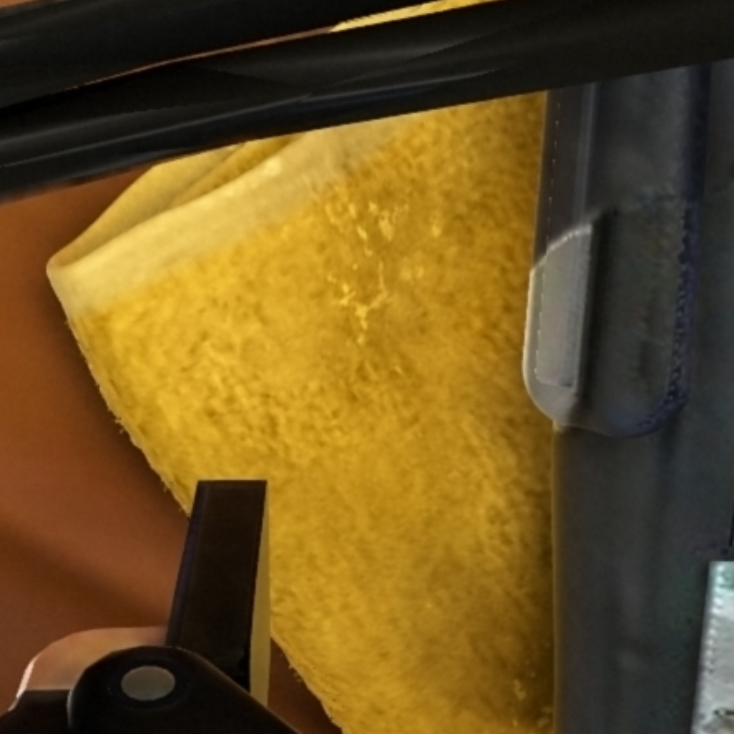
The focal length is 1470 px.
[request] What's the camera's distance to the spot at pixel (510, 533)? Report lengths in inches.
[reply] 9.4 in.
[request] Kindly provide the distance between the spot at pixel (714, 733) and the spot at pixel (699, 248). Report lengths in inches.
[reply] 2.6 in.
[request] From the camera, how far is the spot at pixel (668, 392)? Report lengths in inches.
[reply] 7.7 in.
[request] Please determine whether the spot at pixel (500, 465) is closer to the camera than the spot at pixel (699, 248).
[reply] No.
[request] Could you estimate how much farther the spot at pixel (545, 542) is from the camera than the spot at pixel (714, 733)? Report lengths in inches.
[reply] 1.3 in.
